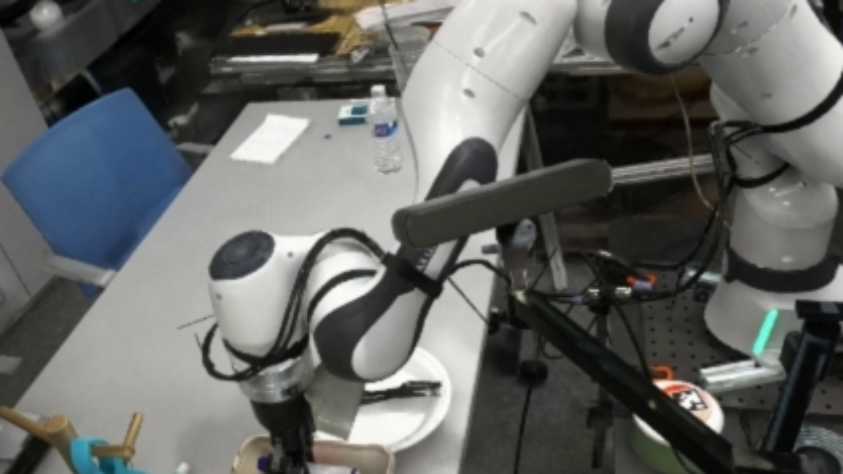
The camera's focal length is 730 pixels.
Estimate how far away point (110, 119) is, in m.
1.893
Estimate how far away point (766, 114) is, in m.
0.786
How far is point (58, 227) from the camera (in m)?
1.770
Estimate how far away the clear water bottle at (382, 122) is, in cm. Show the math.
Actual span ≈ 17.1 cm
Edges: (378, 95), (390, 170)
Span in the image = √((390 − 378)² + (170 − 95)²) = 76 px
Depth = focal length × actual span ÷ span in the image = 730 × 17.1 ÷ 76 = 164.3 cm
